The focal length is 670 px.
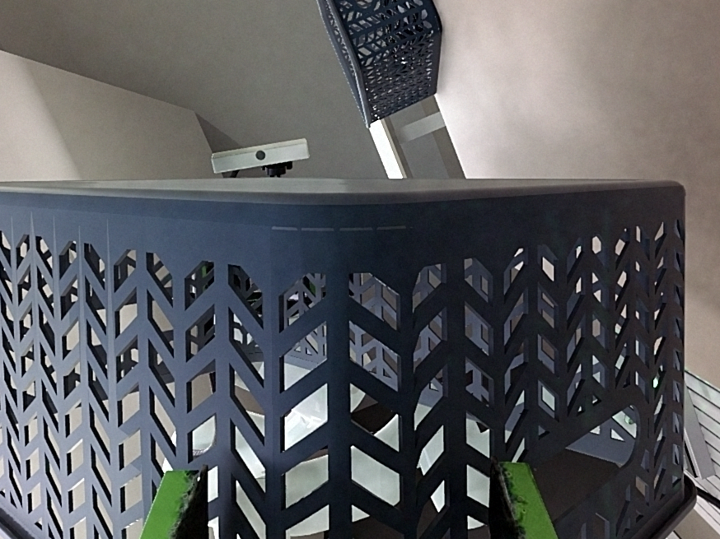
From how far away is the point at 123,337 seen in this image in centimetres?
18.4

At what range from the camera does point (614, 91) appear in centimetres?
44.6

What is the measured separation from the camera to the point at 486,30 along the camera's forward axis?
69.3 centimetres

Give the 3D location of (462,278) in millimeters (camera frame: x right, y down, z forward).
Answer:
(23, 2, 150)

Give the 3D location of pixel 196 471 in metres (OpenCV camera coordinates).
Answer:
(-0.036, 0.045, 0.149)

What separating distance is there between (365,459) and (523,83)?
0.64 metres

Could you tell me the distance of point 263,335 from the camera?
14.2cm

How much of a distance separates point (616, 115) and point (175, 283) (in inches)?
15.15

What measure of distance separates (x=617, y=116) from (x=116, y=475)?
39.7 cm

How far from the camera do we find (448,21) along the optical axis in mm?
849

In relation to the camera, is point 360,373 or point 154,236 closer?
point 360,373

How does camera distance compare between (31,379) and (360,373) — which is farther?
(31,379)

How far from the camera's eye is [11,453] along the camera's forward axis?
0.25 metres

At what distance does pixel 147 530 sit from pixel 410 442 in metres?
0.06

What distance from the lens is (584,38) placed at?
461mm

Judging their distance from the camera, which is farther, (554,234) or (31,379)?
(31,379)

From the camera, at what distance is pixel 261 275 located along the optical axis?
0.14 meters
